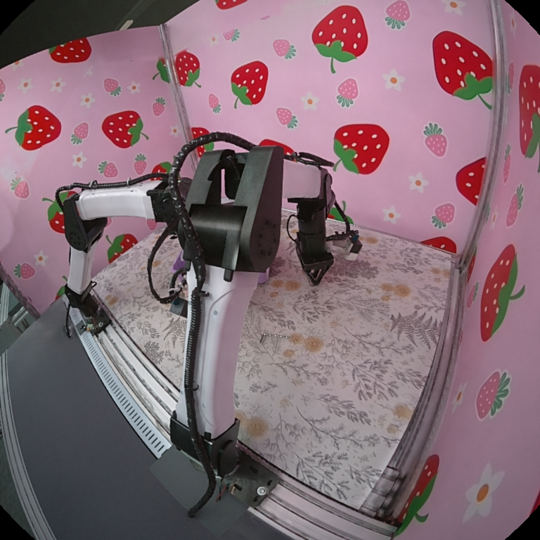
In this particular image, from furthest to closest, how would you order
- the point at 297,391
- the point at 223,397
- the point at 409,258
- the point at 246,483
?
1. the point at 409,258
2. the point at 297,391
3. the point at 246,483
4. the point at 223,397

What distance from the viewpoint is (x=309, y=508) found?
0.245 m

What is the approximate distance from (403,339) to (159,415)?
521mm

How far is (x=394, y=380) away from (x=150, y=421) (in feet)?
1.579

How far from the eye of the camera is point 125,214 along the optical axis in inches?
14.97

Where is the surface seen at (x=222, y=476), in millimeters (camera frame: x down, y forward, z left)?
(276, 245, 64)

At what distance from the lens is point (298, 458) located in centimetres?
31.7

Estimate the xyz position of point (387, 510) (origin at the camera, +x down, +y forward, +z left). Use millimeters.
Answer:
(400, 234, -196)

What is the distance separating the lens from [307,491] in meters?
0.269

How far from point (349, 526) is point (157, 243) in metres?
0.519

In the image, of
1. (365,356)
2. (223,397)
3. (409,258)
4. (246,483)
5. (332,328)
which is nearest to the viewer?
(223,397)

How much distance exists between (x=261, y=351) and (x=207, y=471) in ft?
0.946

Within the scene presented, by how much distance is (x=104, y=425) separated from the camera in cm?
37.3

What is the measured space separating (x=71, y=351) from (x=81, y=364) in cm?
8.6

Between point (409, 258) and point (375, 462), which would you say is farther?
point (409, 258)

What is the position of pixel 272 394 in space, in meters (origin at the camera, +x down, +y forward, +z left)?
(0.230, 0.414, -0.005)

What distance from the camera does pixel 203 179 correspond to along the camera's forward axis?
0.782 ft

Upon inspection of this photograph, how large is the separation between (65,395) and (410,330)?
2.830 ft

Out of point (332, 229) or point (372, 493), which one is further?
point (332, 229)

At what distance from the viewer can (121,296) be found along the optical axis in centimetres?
70.0

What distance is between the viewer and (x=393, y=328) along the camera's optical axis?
47.6 cm

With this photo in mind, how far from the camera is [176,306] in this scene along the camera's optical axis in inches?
16.54

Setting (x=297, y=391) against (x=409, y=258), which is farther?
(x=409, y=258)
